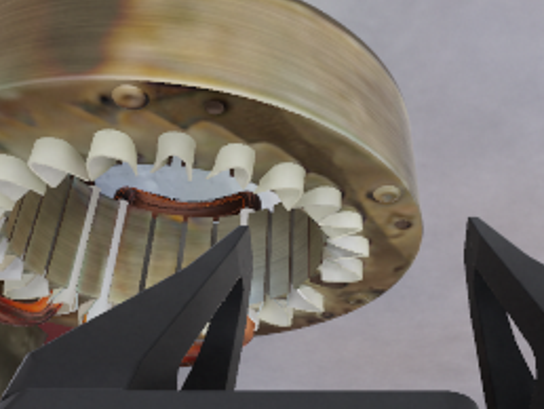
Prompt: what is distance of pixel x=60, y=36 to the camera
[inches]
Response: 5

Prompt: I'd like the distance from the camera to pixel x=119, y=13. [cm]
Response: 13

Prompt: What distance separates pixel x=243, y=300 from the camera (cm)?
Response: 16

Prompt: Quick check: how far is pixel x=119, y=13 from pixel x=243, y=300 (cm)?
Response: 8

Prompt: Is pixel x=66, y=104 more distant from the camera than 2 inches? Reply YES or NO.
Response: YES

